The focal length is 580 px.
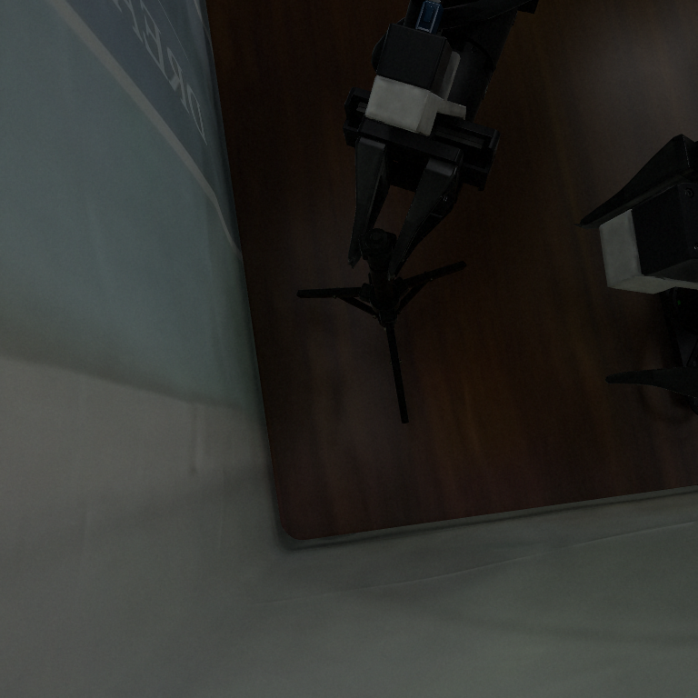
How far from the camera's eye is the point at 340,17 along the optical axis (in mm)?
674

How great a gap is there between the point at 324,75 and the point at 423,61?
0.420 metres

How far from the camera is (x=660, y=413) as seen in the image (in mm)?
567

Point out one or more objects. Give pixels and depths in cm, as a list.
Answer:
- black mini tripod (382, 305): 46.2 cm

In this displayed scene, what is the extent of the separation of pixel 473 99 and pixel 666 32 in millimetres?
422

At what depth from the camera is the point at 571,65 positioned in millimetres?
641

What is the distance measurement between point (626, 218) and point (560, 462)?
0.375 m

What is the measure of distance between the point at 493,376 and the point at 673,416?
17.7cm

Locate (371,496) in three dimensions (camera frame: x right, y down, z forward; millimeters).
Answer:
(22, 146, 572)

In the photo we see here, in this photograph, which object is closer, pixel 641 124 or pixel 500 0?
pixel 500 0

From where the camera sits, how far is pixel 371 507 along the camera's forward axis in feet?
1.870

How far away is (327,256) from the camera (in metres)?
0.621

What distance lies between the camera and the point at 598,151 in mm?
621

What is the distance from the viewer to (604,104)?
63.0 cm

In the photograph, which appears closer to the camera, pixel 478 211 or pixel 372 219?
pixel 372 219

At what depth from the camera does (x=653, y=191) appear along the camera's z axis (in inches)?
12.33

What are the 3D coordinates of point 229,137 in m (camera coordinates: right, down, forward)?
(-0.135, -0.239, 0.655)

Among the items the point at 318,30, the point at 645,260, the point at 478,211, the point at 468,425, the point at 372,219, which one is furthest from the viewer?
the point at 318,30
